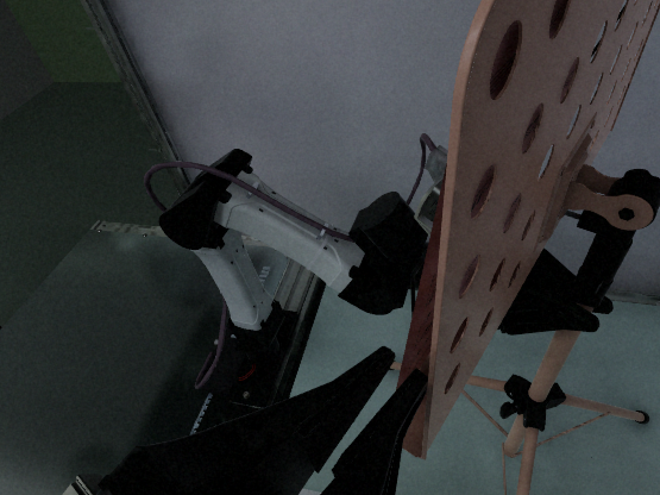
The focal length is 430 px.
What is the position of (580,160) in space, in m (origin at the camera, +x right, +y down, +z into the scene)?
(0.165, -0.058, 0.281)

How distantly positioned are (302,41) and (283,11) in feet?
0.17

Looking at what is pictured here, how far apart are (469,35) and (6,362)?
1.14 m

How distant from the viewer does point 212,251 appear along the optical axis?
585mm

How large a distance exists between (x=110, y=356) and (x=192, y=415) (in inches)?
9.69

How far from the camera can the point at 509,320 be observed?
40.4cm

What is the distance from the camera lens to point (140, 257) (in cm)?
109.5

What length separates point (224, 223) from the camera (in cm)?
52.5

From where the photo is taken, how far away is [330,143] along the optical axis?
2.729 feet

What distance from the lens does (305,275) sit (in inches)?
38.64

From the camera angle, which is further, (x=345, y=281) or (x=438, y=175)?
(x=345, y=281)

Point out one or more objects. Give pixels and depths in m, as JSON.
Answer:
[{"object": "pink folding music stand", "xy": [475, 116], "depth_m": 0.106}]

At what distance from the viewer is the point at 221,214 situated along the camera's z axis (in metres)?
0.51

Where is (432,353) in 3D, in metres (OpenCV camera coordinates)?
(0.040, 0.042, 0.171)

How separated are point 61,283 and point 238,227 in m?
0.77

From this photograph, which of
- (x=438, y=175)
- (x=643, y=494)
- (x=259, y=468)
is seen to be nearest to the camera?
(x=259, y=468)

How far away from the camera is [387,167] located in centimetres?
83.6

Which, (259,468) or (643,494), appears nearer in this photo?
(259,468)
